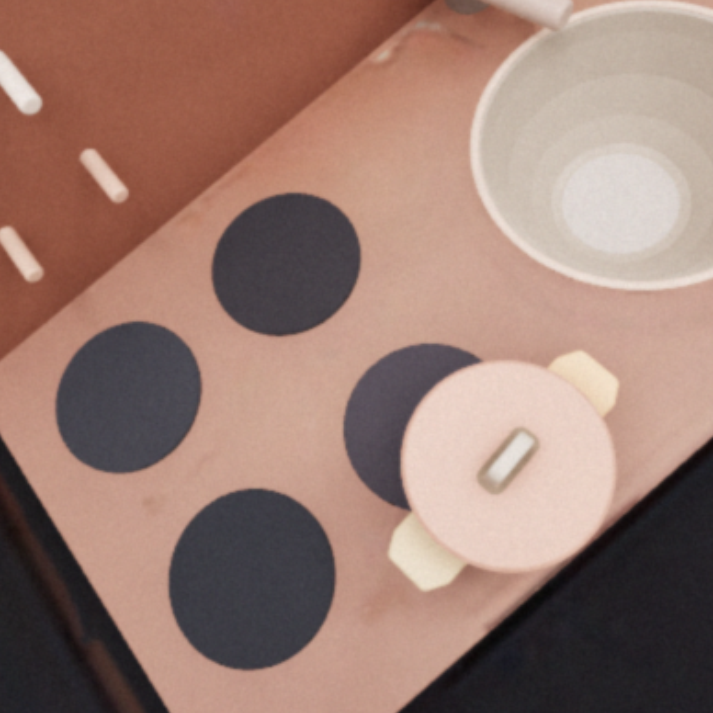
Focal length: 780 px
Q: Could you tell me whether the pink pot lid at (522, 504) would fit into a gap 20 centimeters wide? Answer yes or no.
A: yes
